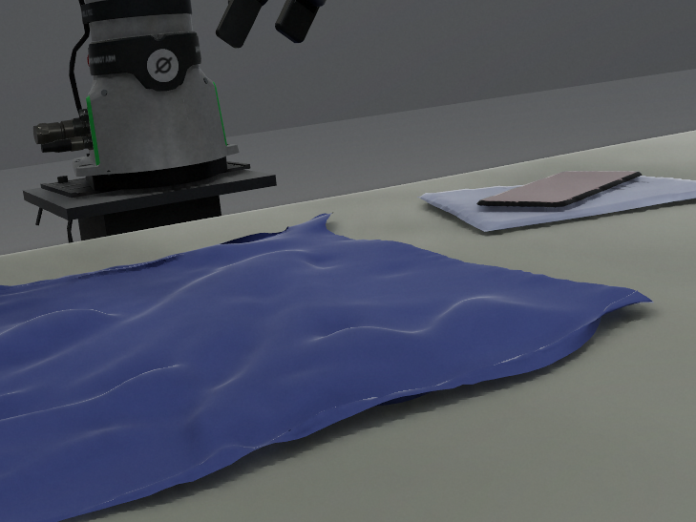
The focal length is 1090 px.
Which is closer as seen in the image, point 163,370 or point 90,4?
point 163,370

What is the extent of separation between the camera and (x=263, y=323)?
612 mm

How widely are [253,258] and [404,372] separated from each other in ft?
0.990

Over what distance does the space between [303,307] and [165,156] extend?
1.869ft

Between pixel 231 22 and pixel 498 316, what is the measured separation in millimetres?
344

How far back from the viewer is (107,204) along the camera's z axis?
111.8 centimetres

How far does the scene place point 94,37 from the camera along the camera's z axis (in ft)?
3.796

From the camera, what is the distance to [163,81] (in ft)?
3.749

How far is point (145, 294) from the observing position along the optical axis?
734 millimetres

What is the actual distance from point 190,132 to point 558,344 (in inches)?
28.60

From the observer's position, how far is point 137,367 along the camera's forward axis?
0.551 m

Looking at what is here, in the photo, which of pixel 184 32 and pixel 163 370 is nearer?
pixel 163 370

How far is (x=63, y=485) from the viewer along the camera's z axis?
0.417m

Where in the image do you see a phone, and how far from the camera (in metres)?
(551,193), 0.892 metres

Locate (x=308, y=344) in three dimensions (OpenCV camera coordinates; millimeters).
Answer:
(-19, 41, 542)

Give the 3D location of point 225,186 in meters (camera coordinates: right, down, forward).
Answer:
(-0.131, -0.080, 1.173)

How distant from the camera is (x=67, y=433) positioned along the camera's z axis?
46.6cm

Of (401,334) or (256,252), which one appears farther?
(256,252)

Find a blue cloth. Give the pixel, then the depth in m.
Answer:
[1,433], 0.468 m
